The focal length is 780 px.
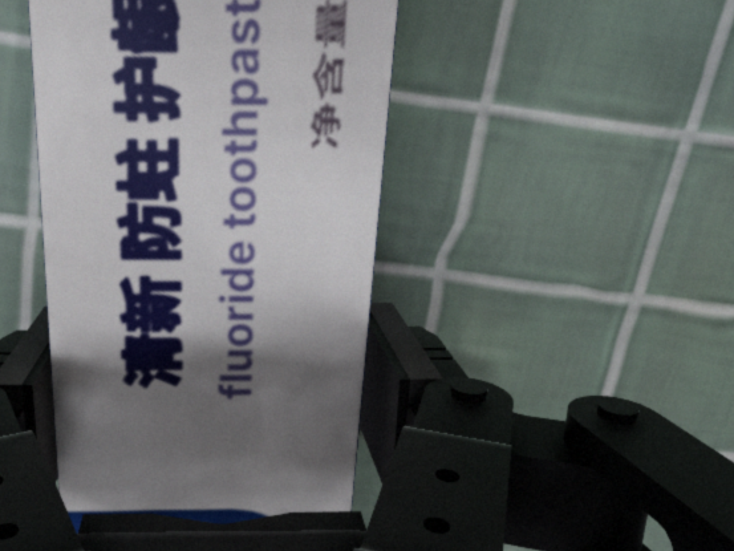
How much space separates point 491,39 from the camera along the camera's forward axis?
17.1 cm

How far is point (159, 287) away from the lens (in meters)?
0.117

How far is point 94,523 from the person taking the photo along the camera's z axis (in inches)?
3.19

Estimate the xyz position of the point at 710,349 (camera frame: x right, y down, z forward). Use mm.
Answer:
(80, 18, 206)

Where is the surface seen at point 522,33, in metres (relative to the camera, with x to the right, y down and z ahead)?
(0.031, -0.051, 0.172)

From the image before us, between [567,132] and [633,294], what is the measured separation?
0.043 m

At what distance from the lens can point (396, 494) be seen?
80mm

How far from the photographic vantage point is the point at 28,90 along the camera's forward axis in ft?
0.502

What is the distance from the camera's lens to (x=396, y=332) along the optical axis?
5.41 inches

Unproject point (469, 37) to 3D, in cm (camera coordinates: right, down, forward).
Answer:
(2.0, -5.0, 17.0)

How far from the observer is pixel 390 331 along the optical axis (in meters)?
0.138

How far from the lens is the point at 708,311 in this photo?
0.203m

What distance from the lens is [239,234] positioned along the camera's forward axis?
0.117 metres

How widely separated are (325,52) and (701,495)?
72 mm
